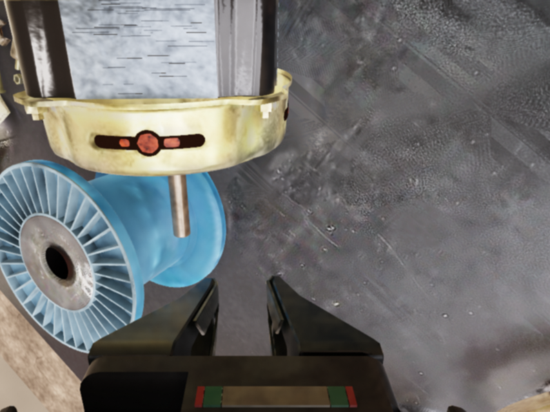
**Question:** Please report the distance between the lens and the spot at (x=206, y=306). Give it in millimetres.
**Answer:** 135 millimetres

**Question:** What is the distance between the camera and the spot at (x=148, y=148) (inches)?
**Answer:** 6.3 inches

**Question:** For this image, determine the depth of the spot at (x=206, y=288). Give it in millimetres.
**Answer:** 156 millimetres

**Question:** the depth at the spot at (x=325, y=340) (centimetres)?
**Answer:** 10.6 centimetres

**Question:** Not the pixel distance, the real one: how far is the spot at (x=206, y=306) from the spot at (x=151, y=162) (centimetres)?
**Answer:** 6.3 centimetres

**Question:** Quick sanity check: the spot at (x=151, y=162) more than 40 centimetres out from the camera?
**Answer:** no

